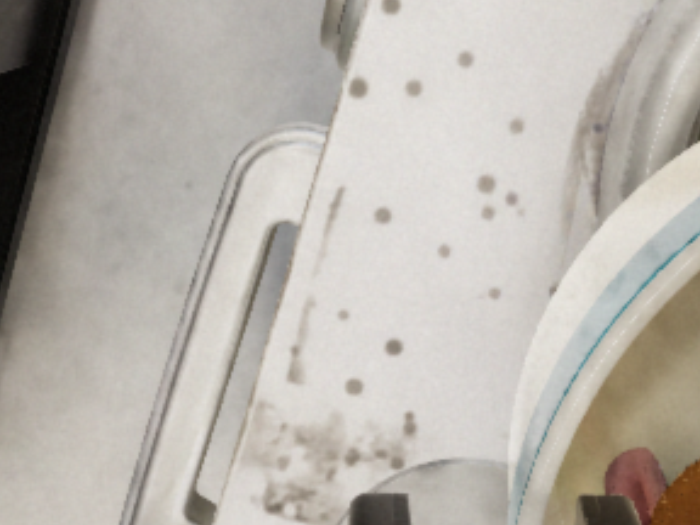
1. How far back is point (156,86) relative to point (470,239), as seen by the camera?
Estimated 57.2 cm.
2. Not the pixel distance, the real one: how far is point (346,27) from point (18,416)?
approx 65.8 cm
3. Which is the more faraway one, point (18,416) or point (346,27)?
That would be point (18,416).
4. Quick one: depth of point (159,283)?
Point (159,283) sits about 83.3 cm away.
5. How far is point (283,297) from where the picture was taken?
Looks like 23.7 cm.
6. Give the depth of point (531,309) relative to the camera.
Close to 23.4 cm.
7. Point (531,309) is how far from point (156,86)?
59.9 cm
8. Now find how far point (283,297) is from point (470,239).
I get 3.5 cm.
